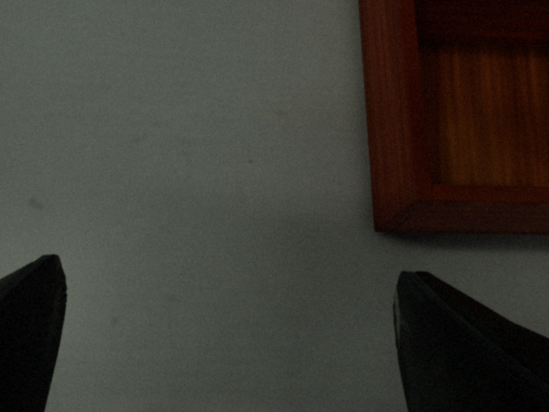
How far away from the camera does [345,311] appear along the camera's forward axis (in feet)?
0.983

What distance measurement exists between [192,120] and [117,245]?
2.43 inches

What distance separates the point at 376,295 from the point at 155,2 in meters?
0.157

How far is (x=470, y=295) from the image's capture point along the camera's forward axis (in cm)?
31.1

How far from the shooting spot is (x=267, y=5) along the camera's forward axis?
330 mm

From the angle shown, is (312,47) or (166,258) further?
(312,47)

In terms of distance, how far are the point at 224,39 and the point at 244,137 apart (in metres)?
0.047

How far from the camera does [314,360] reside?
293 mm

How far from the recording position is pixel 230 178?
1.003ft

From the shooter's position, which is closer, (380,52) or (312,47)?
(380,52)

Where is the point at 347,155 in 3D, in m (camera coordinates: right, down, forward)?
(0.031, -0.022, 0.318)

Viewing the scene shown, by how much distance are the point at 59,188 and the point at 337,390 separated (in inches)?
5.30

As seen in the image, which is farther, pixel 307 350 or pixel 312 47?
pixel 312 47

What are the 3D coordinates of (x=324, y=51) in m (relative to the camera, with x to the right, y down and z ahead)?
(0.022, -0.069, 0.329)

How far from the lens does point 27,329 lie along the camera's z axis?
0.126 meters

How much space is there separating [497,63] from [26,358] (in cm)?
27.2

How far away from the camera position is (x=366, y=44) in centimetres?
32.3

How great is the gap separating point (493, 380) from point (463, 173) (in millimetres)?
232

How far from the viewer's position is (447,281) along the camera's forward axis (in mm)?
311

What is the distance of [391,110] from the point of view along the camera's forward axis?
290mm

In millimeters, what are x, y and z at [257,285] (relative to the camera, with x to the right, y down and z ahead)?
(-7, 31, 296)
